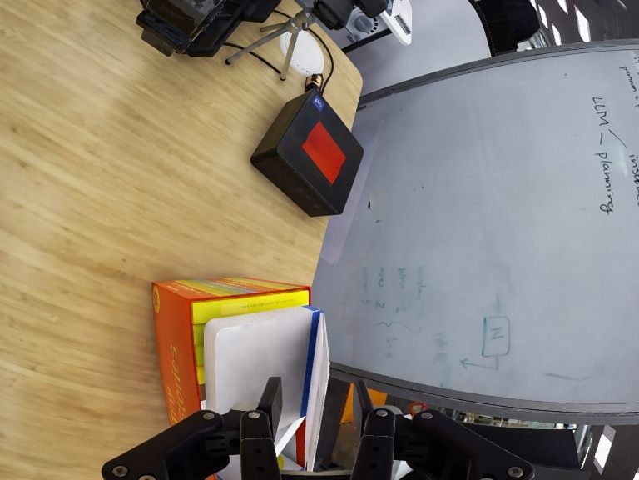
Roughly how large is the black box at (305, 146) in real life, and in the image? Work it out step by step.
Actual size: about 12.5 cm
Endpoints: (275, 119), (351, 188)
Size in pixels = sqrt((351 - 275)^2 + (188 - 119)^2) = 103 px
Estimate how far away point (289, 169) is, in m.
0.285
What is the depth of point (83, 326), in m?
0.172
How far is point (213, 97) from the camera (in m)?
0.265
